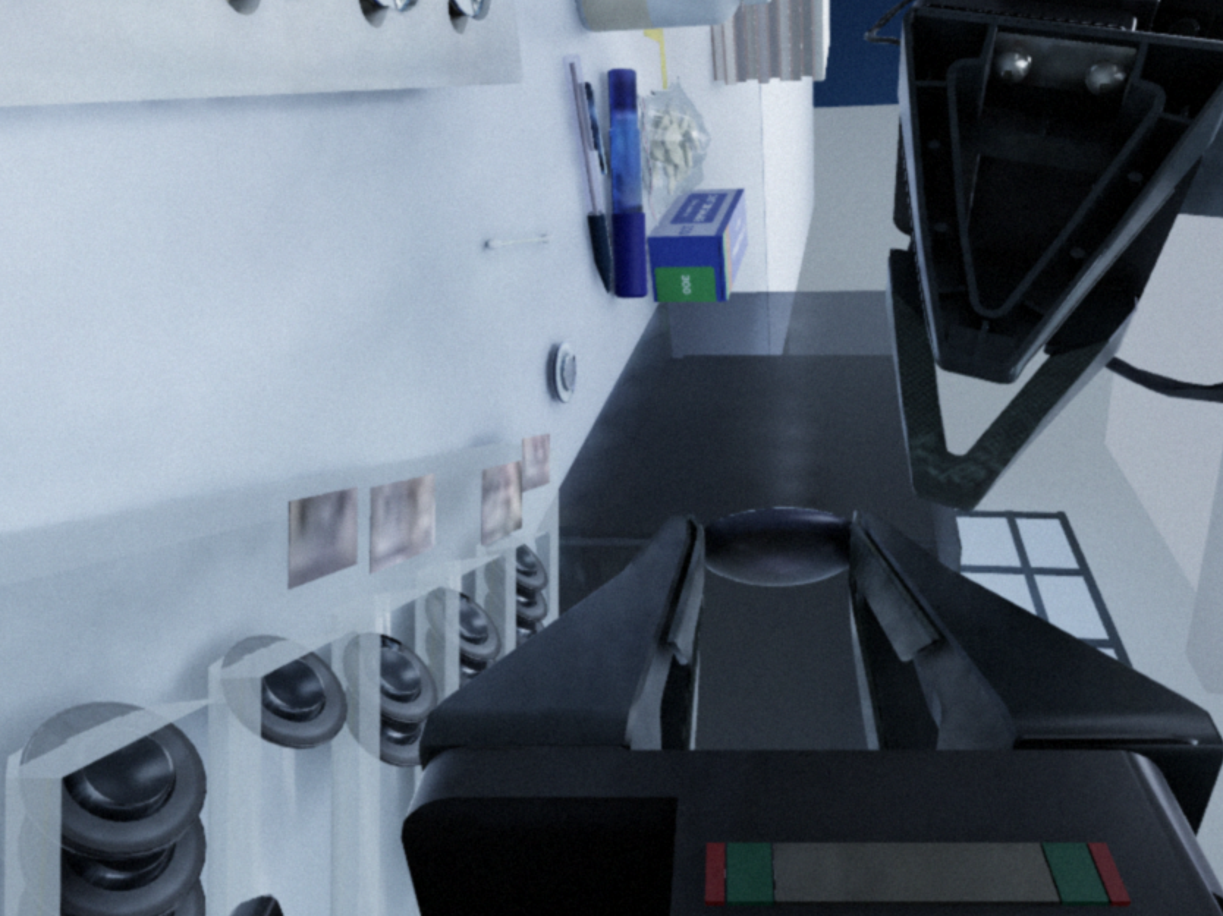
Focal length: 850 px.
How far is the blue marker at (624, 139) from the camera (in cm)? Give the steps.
Physical span ≈ 8.5 cm
Edges: (621, 69), (628, 212)
Span in the image = √((628 - 621)² + (212 - 69)²) = 143 px
Depth = focal length × physical span / span in the image = 850 × 8.5 / 143 = 50.5 cm
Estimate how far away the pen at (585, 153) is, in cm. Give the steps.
Physical span ≈ 13.6 cm
Edges: (570, 54), (608, 292)
Span in the image = √((608 - 570)² + (292 - 54)²) = 241 px
Depth = focal length × physical span / span in the image = 850 × 13.6 / 241 = 48.0 cm
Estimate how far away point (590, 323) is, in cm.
49.8
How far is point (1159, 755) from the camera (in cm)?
8.1
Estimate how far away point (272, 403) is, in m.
0.224
